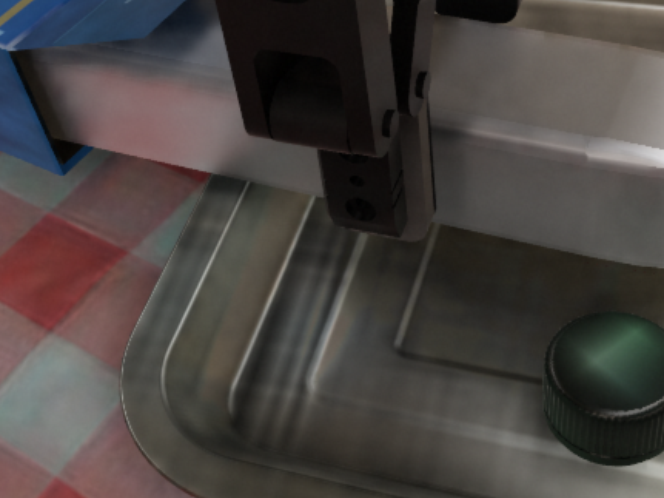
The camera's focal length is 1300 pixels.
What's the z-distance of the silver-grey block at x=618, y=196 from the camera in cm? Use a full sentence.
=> Measured from the camera, the silver-grey block at x=618, y=196 is 27.8 cm away.
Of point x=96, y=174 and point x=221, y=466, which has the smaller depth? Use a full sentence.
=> Of point x=96, y=174 and point x=221, y=466, nearest the camera position is point x=221, y=466.
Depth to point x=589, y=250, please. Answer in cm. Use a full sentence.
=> The distance from the camera to point x=589, y=250 is 29.5 cm.
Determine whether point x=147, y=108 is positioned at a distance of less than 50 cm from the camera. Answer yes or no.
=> yes
